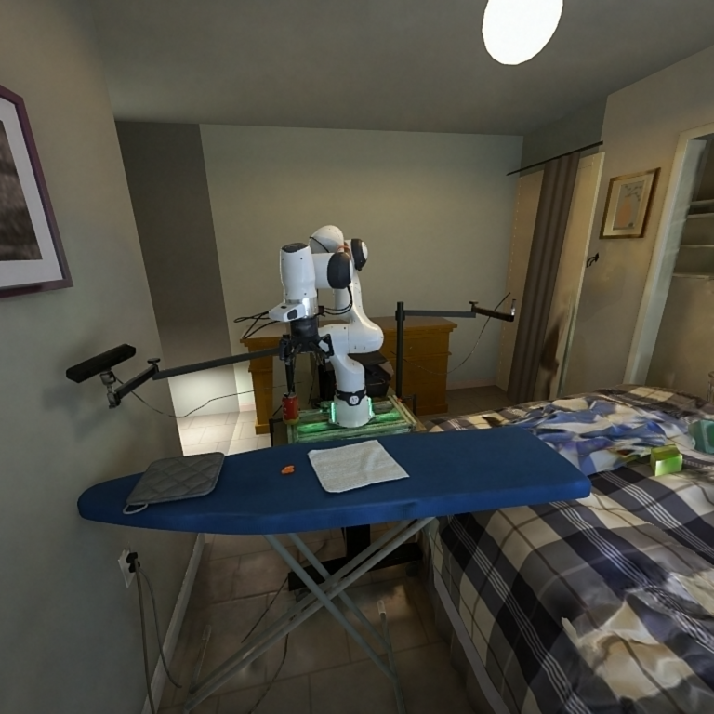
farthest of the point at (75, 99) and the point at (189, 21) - the point at (189, 21)
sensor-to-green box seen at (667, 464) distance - 1118 mm
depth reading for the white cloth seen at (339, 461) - 1014 mm
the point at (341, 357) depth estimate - 1238 mm
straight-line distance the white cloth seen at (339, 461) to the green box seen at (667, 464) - 1074 mm
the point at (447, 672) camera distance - 1266 mm
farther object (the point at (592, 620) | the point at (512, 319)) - the point at (512, 319)
